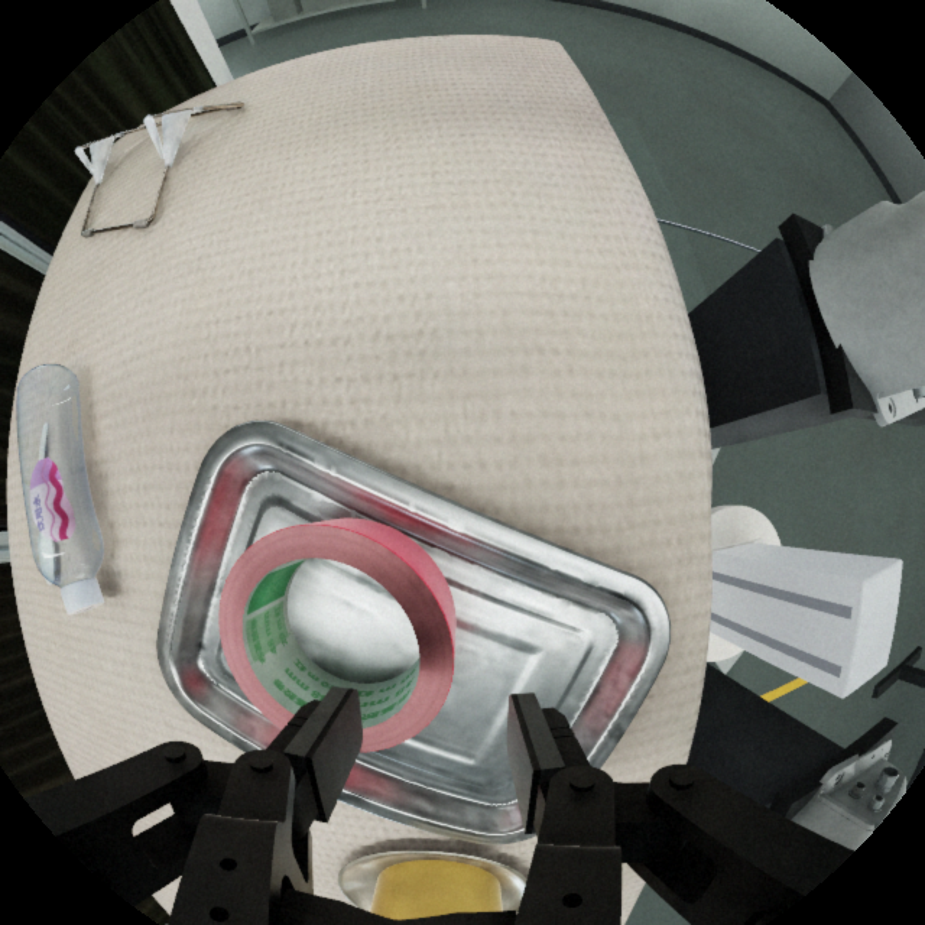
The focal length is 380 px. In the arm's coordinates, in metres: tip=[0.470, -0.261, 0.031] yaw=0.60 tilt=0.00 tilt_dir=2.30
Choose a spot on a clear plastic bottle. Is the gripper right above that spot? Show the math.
Clear plastic bottle: pixel (46, 429)
Going straight down, the gripper lands at: (439, 669)
Error right in the picture ≈ -0.263 m
Error up in the picture ≈ 0.100 m
Picture right, in the arm's axes = (cos(yaw), sin(yaw)) = (cos(0.60), sin(0.60)) = (0.825, 0.565)
Picture up, in the arm's axes = (-sin(yaw), cos(yaw)) = (-0.565, 0.825)
Move = error right · picture right + error up · picture up = -0.263 · (0.825, 0.565) + 0.100 · (-0.565, 0.825) = (-0.273, -0.066) m
Goal = tip + move = (0.470, -0.261) + (-0.273, -0.066) = (0.197, -0.327) m
Distance to move = √((-0.273)² + (-0.066)²) = 0.281 m
Lined up (within 0.02 m)? 0.281 ≥ 0.02, so no
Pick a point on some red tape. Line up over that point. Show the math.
Red tape: pixel (260, 601)
Going straight down, the gripper lands at: (439, 669)
Error right in the picture ≈ -0.080 m
Error up in the picture ≈ 0.017 m
Picture right, in the arm's axes = (cos(yaw), sin(yaw)) = (cos(0.60), sin(0.60)) = (0.825, 0.565)
Picture up, in the arm's axes = (-sin(yaw), cos(yaw)) = (-0.565, 0.825)
Move = error right · picture right + error up · picture up = -0.080 · (0.825, 0.565) + 0.017 · (-0.565, 0.825) = (-0.076, -0.031) m
Goal = tip + move = (0.470, -0.261) + (-0.076, -0.031) = (0.394, -0.292) m
Distance to move = √((-0.076)² + (-0.031)²) = 0.082 m
Lined up before moving (within 0.02 m)? 0.082 ≥ 0.02, so no
